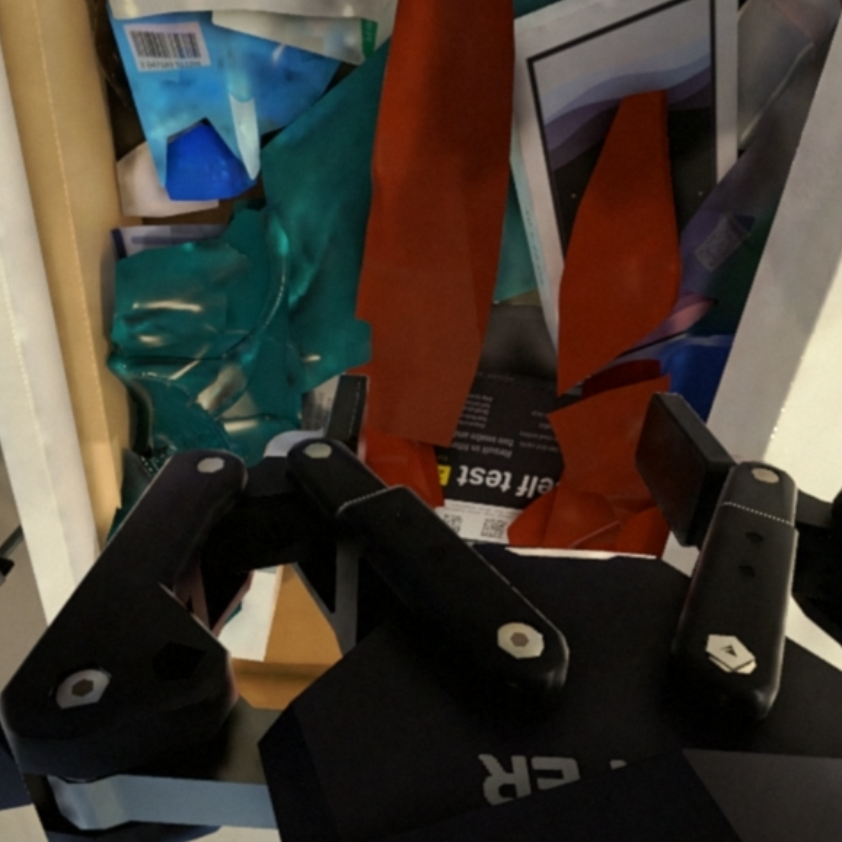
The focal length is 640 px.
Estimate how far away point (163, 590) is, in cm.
8.5
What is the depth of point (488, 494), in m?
0.381
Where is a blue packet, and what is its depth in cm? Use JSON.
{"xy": [267, 86], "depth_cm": 29.0}
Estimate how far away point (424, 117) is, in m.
0.251
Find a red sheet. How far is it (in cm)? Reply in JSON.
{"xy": [437, 29], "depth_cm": 23.6}
